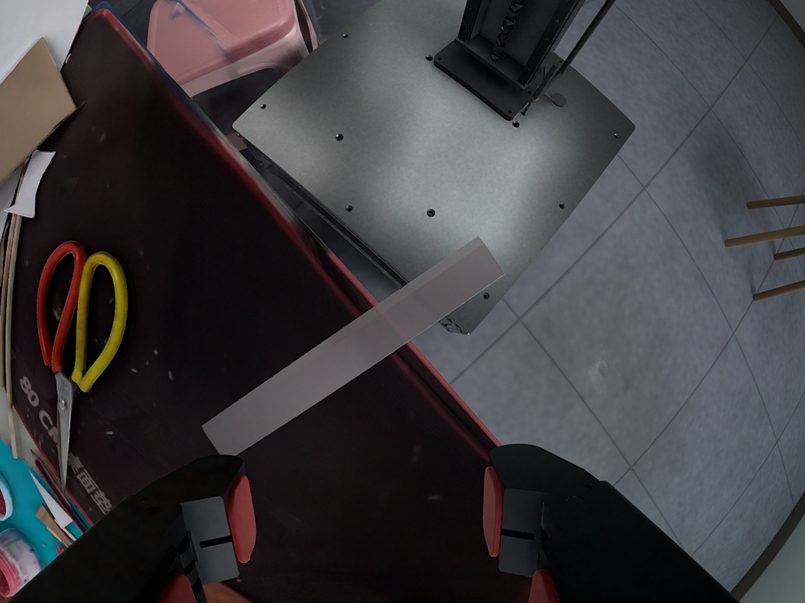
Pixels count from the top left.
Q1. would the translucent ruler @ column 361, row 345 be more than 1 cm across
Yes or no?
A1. Yes

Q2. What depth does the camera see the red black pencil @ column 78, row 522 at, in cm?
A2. Approx. 23.7 cm

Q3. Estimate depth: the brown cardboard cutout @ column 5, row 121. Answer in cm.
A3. Approx. 21.3 cm

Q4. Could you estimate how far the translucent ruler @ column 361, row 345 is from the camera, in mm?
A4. Approx. 227 mm

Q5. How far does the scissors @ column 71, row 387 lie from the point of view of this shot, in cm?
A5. Approx. 23.1 cm

